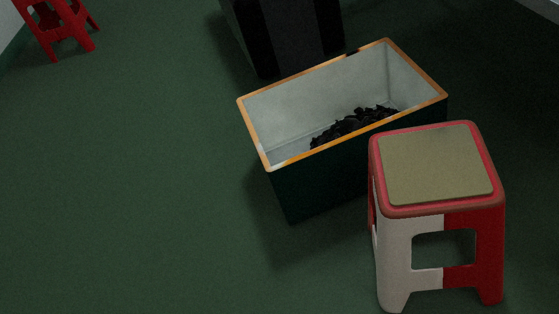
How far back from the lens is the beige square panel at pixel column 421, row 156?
~1.08 m
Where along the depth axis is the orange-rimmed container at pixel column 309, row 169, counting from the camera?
~1.42 m
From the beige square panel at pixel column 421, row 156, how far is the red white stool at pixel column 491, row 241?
~0.26 m
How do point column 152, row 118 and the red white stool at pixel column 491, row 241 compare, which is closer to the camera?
The red white stool at pixel column 491, row 241
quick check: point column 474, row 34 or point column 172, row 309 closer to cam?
Point column 172, row 309
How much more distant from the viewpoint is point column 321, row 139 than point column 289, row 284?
~0.31 m
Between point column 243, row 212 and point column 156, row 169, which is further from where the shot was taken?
Point column 156, row 169
